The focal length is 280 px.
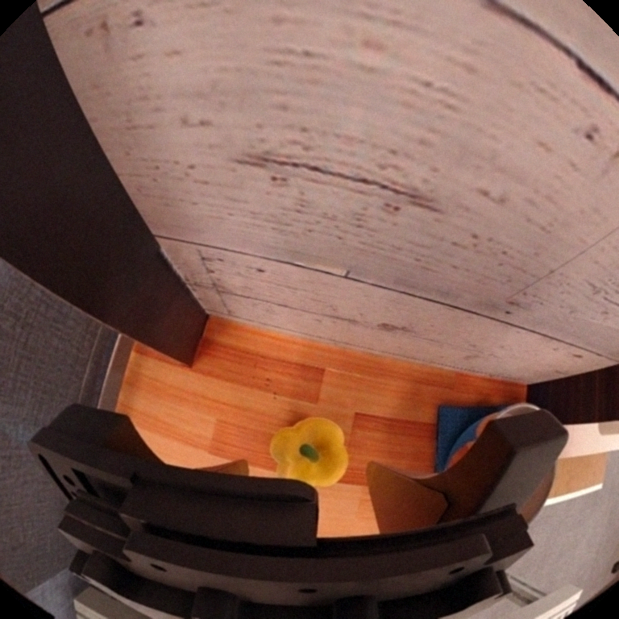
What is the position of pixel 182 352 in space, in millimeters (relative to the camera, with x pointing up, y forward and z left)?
(-31, 188, 91)

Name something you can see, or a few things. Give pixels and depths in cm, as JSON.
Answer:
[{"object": "yellow vegetable", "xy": [300, 458], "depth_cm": 14.9}]

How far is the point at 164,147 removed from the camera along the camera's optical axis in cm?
6.5

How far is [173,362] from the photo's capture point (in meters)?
0.21

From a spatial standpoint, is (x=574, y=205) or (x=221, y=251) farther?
(x=221, y=251)

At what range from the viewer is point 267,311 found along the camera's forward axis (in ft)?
0.61

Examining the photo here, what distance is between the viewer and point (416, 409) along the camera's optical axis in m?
0.22

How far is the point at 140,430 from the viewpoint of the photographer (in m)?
0.19

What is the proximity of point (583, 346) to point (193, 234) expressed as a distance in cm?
22.7

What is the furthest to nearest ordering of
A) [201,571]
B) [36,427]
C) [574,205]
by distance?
1. [36,427]
2. [574,205]
3. [201,571]

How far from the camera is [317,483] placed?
147mm

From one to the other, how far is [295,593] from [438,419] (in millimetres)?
229

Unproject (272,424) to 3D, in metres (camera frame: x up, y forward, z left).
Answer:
(-0.089, 0.207, 0.028)

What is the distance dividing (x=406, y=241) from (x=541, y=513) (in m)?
1.35

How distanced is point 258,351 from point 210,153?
0.18 metres

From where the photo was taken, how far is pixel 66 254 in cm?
6.2

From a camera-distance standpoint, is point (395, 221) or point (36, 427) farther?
point (36, 427)

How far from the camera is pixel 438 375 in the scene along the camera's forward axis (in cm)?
23.1
